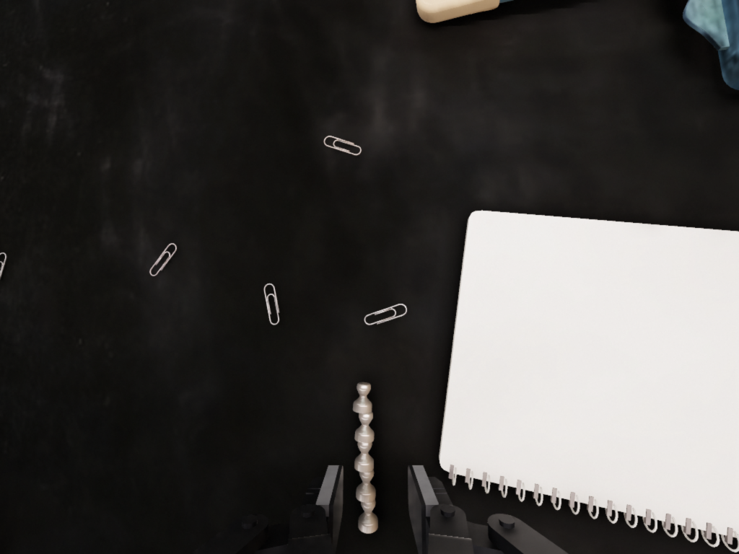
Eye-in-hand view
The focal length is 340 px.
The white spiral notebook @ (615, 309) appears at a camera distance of 18 centimetres.
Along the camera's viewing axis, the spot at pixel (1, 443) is 23 centimetres out.
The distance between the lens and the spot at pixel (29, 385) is 23 centimetres.
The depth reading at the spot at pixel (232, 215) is 22 centimetres.
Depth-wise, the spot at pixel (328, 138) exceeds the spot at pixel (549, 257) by 4 centimetres.
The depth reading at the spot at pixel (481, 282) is 19 centimetres.
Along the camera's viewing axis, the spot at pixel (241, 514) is 20 centimetres out.
